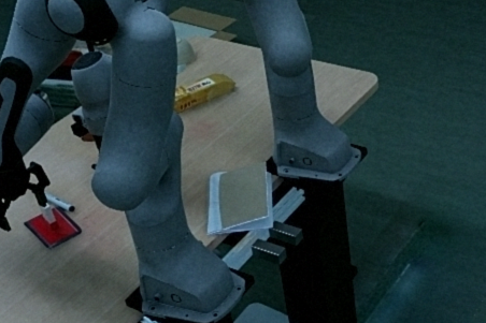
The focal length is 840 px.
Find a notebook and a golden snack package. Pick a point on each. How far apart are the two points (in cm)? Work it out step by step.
Notebook: pixel (230, 201), depth ≈ 197.0 cm
Golden snack package: pixel (211, 85), depth ≈ 235.0 cm
Gap across the image ≈ 32.2 cm
Depth gap = 235.0 - 197.0 = 38.0 cm
Distance = √(gap across the image² + depth gap²) = √(32.2² + 38.0²) = 49.8 cm
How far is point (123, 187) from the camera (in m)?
1.46
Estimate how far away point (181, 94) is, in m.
2.32
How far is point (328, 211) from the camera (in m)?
2.16
